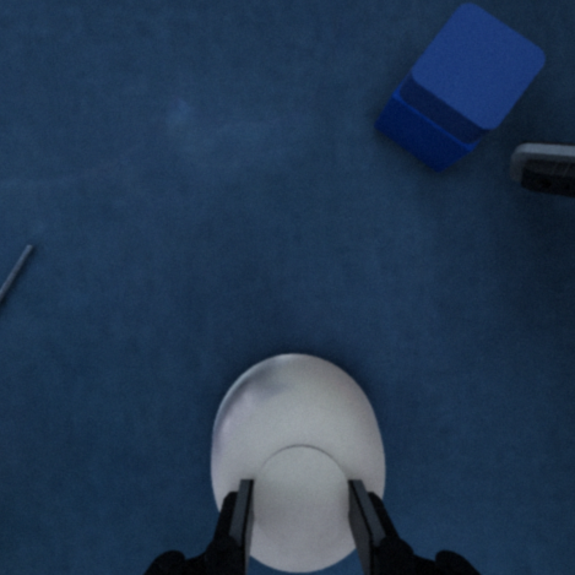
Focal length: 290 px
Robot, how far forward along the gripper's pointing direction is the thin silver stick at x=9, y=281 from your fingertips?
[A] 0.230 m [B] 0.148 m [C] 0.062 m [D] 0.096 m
[C] 0.062 m
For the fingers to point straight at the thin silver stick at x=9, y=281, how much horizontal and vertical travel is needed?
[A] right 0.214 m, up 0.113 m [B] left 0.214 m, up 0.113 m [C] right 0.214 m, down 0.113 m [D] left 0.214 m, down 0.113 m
[B] left 0.214 m, up 0.113 m
